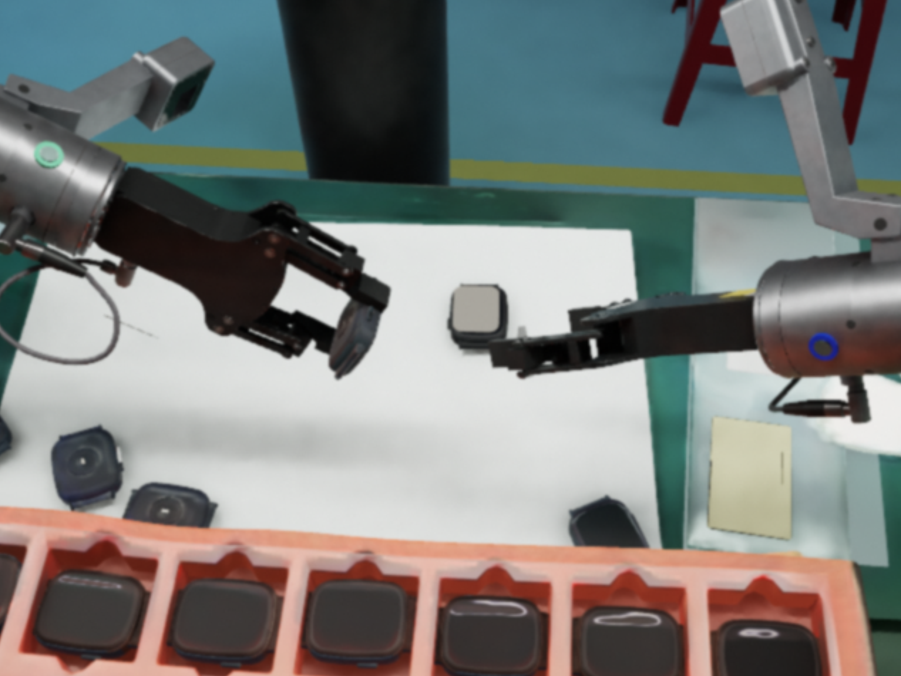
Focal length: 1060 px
Question: Estimate the pale card @ x=745, y=493's real width, not how big it looks in the image. Use m. Return JSON.
Answer: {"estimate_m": 0.054}

Question: Tell me how far into the scene the pale card @ x=745, y=493 sits, measured from the camera. Use m. Return JSON.
Answer: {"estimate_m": 0.696}

